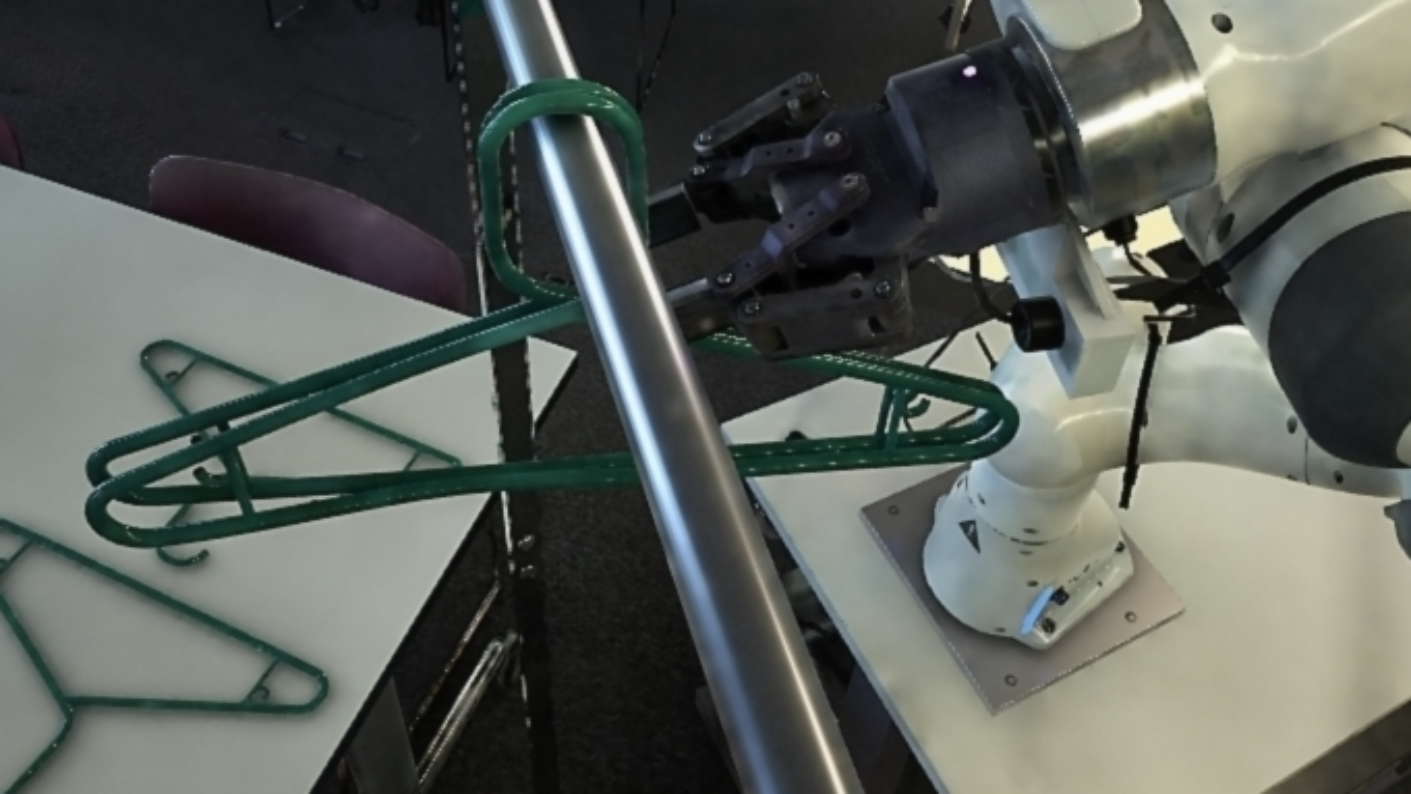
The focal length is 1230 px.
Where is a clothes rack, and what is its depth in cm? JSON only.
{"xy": [670, 436], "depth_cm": 33.2}
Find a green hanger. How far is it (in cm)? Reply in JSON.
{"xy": [537, 479], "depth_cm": 57.6}
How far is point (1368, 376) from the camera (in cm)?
42.4
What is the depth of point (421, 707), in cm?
188.5
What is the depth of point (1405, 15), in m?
0.419
